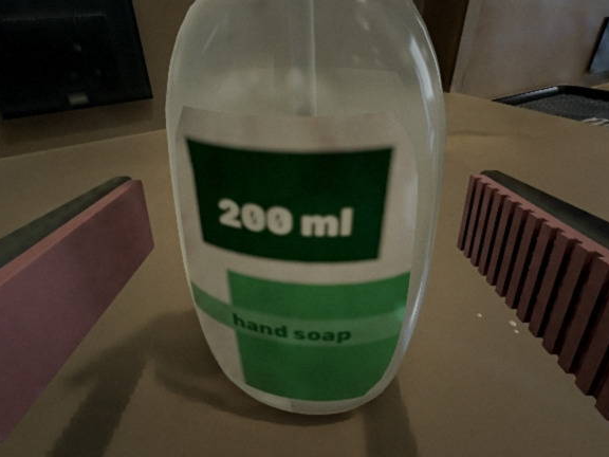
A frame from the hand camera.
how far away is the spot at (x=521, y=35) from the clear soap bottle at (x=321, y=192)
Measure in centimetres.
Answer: 67.8 centimeters
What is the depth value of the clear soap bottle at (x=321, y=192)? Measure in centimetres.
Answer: 6.8 centimeters
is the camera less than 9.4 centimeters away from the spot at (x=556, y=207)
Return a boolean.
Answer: True
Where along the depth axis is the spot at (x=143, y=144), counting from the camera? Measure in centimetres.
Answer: 32.7 centimeters
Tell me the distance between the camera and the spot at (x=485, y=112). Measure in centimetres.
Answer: 39.4 centimeters
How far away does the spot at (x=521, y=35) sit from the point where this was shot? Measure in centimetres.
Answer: 58.3 centimeters
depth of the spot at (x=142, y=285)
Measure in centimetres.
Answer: 16.8 centimeters
